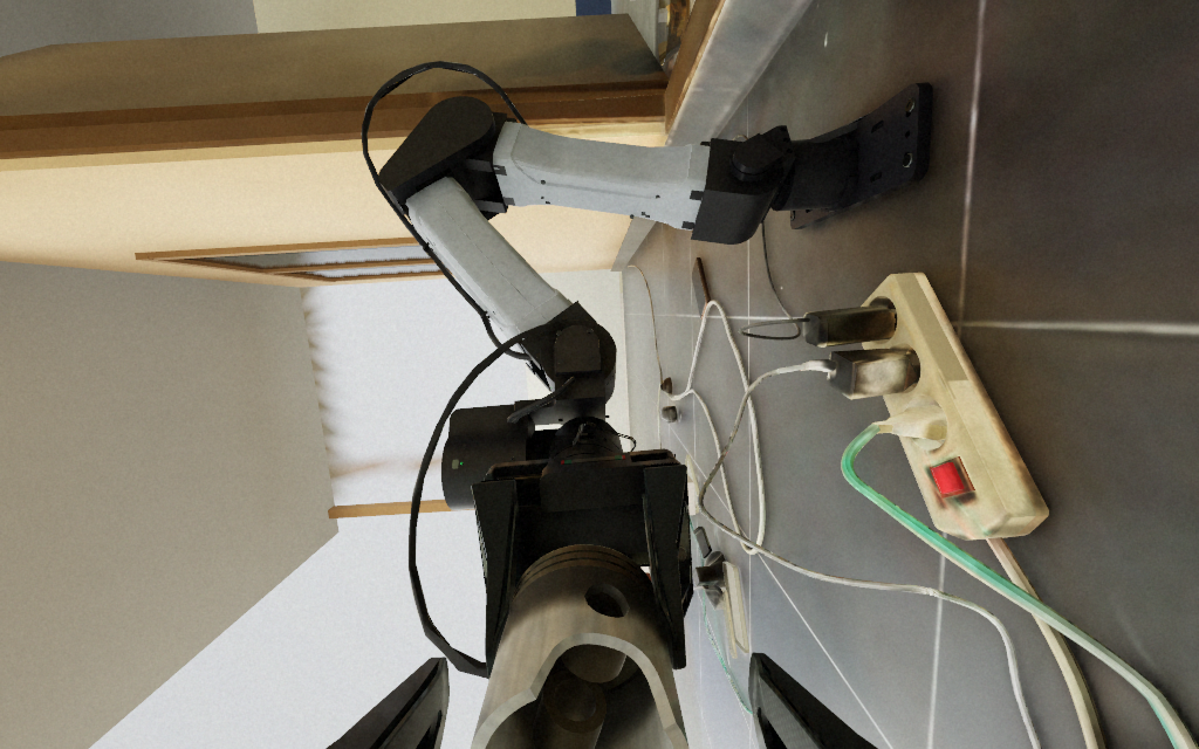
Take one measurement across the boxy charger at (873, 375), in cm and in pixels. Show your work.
Physical size ≈ 3.8 cm
Endpoints: (872, 348), (875, 396)
Size in pixels = √((875 − 872)² + (396 − 348)²) = 48 px
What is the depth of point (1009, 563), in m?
0.254
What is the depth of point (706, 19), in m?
0.532
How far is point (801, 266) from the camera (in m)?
0.511
